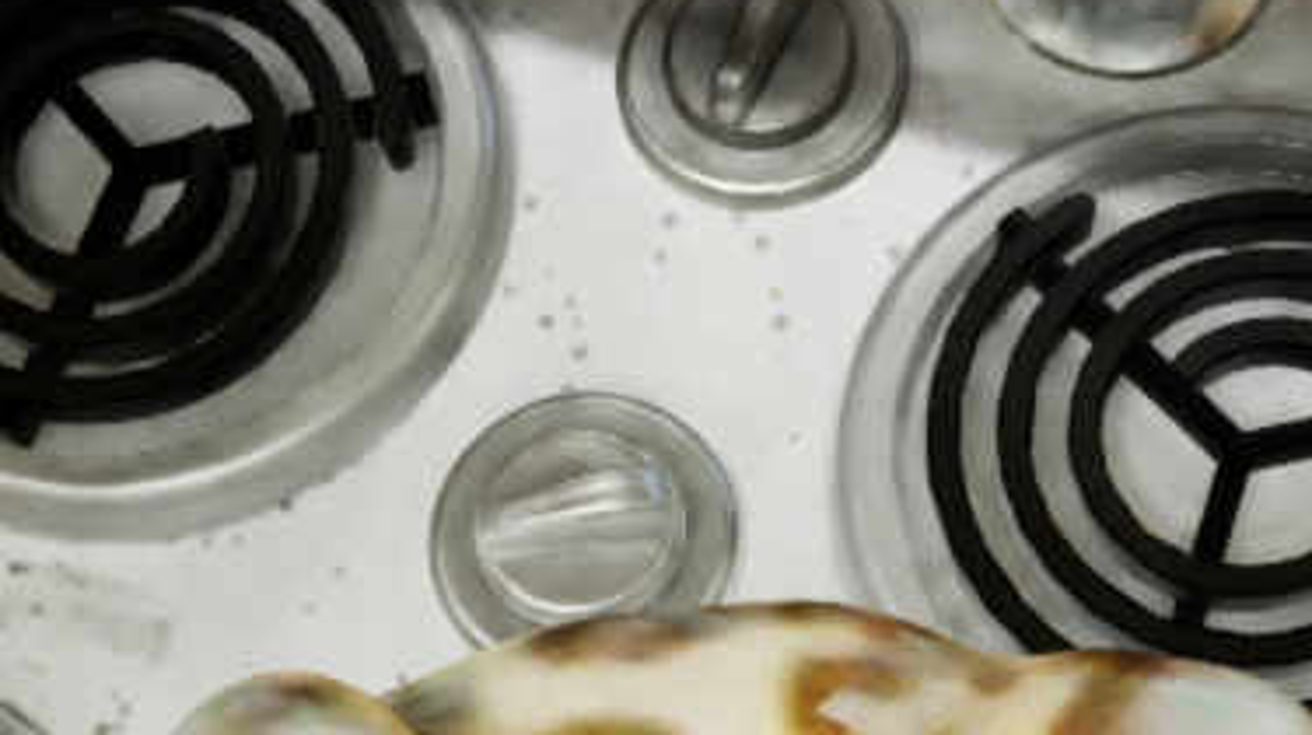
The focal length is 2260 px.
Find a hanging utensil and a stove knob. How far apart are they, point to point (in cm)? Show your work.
Hanging utensil: at (1173, 12), depth ≈ 33.6 cm
Stove knob: at (621, 523), depth ≈ 37.3 cm
Difference across the image ≈ 11.1 cm
Depth difference = 37.3 - 33.6 = 3.7 cm
Straight-line distance = √(difference across the image² + depth difference²) = √(11.1² + 3.7²) = 11.7 cm
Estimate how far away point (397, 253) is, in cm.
40.4
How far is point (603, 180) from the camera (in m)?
0.41
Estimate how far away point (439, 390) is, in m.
0.40
